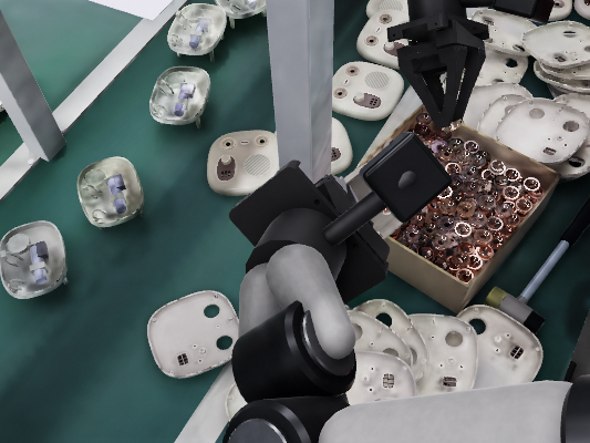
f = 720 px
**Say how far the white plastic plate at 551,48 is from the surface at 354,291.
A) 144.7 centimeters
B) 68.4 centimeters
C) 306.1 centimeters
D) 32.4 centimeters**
B) 68.4 centimeters

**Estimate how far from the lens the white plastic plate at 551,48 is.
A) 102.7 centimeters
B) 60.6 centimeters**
A) 102.7 centimeters

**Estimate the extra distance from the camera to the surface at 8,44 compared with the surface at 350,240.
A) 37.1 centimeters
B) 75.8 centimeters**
A) 37.1 centimeters

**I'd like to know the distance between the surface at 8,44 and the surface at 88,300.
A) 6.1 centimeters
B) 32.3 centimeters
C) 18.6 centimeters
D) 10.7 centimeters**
B) 32.3 centimeters

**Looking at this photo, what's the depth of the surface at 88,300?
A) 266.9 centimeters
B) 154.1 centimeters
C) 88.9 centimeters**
C) 88.9 centimeters

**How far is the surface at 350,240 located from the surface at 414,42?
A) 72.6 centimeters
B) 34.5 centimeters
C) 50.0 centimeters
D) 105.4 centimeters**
B) 34.5 centimeters

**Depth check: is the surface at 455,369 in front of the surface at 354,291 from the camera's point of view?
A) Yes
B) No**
B) No

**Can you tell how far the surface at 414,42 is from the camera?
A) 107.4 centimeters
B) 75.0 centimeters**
B) 75.0 centimeters

